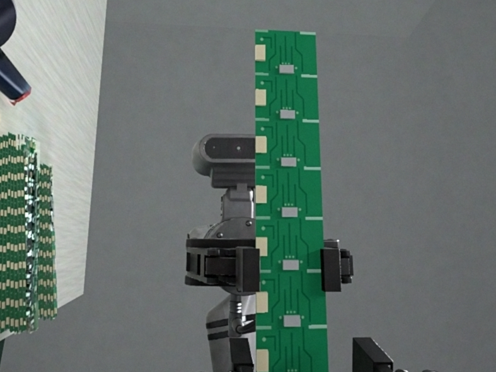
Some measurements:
Query: how do i move the hand so it points straight at the spot at (261, 31), left/right and up/down
Answer in cm. No need to be exact. Leave out the unit. Use signs: + is right and up.
Result: [-1, +14]
Query: Which of the circuit board strip seen at (290, 183) and the spot at (284, 49) is closer to the fingertips?
Result: circuit board strip seen at (290, 183)
Query: What distance lies between the spot at (281, 238) and the tips of the gripper, in cm? No need to be exact. Leave out the unit.
Result: 5
